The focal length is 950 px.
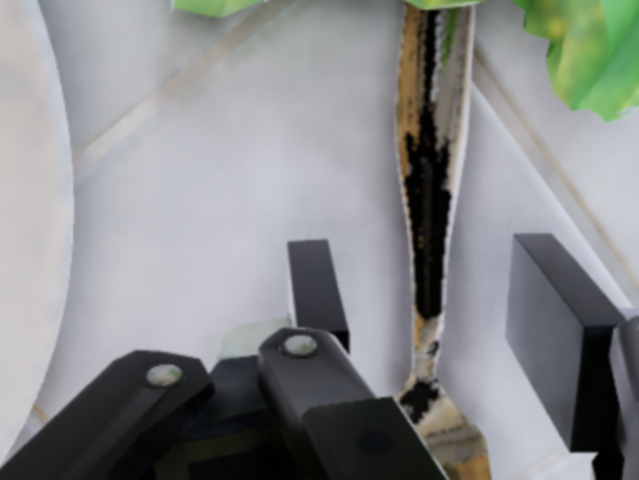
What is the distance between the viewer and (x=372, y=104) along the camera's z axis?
6.87 inches

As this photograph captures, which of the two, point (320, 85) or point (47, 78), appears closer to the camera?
point (47, 78)

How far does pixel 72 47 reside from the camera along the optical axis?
0.166 meters

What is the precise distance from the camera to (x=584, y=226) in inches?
7.41

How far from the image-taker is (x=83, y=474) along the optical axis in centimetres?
9.9

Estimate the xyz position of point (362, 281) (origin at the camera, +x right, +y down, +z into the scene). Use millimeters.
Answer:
(8, 8, 187)

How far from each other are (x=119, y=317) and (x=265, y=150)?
0.045 metres

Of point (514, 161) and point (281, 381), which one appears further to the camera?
point (514, 161)

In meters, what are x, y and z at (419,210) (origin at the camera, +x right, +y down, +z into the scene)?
(0.018, -0.005, 0.177)

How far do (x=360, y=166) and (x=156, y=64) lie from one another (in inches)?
1.65

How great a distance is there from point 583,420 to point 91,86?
10.0cm

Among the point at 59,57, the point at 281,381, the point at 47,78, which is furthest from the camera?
the point at 59,57

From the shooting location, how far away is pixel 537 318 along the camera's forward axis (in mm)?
158

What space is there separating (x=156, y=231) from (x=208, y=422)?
0.220ft

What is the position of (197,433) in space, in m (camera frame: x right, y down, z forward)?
(-0.015, 0.024, 0.118)

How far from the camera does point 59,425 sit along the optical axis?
0.108 meters

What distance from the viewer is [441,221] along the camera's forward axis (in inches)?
6.98

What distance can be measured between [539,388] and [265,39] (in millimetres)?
76

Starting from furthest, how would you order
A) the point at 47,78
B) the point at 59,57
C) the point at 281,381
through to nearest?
1. the point at 59,57
2. the point at 47,78
3. the point at 281,381

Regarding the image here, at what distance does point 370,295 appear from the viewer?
189 mm

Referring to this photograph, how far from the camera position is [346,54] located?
0.171 m

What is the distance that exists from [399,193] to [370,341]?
0.104ft
